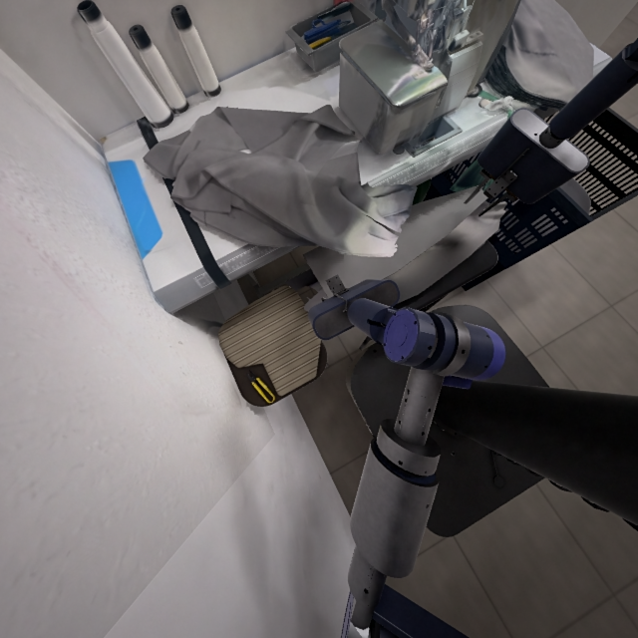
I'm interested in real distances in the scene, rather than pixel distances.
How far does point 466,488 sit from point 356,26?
1341 millimetres

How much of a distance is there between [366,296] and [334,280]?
0.090 metres

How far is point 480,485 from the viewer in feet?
1.983

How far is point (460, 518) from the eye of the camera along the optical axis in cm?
59.0

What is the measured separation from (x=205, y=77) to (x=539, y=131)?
752mm

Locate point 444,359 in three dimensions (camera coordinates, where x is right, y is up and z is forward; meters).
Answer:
(0.115, -0.037, 0.185)

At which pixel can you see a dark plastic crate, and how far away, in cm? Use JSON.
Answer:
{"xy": [617, 124], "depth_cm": 67.3}

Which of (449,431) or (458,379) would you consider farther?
(449,431)

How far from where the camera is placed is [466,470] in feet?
2.022

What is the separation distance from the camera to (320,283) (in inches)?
21.47

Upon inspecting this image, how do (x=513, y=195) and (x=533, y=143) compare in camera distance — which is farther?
(x=513, y=195)

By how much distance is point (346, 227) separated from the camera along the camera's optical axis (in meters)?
0.331

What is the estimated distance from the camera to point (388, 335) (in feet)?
0.728

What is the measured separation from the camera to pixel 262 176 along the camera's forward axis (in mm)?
422

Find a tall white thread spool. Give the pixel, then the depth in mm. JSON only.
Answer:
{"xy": [127, 74], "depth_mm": 440}

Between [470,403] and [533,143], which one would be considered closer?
[533,143]

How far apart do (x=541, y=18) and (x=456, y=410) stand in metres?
0.979

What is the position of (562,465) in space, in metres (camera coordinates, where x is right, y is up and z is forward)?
(0.348, -0.208, 0.287)

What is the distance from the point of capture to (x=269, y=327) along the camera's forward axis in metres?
0.566
